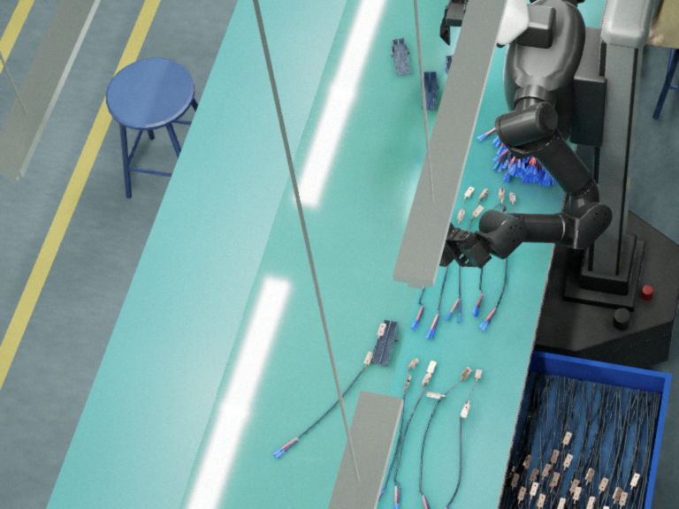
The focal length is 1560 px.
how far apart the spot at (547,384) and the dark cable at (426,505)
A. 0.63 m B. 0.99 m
A.
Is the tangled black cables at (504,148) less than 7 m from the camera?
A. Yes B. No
A.
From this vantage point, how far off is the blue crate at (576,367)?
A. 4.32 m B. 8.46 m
A.
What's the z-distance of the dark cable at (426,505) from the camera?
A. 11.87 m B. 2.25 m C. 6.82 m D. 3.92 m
D.
